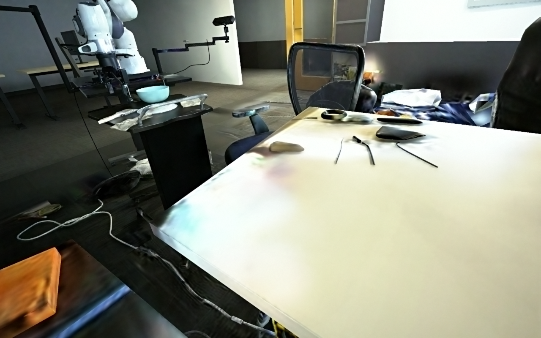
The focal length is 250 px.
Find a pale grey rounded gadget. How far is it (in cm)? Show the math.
Pixel: (353, 117)
Edge pixels: (321, 113), (373, 119)
Apparent size = √((373 − 321)² + (119 − 113)²) = 52 px
Real size ≈ 15.6 cm
Distance = focal length × real size / apparent size = 250 × 15.6 / 52 = 75.0 cm
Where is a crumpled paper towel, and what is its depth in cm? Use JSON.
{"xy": [129, 123], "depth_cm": 103.6}
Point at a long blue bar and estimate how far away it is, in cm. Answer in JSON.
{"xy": [88, 318], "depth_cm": 46.1}
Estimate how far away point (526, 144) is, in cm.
55.6
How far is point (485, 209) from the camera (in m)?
0.379
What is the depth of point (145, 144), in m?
1.092
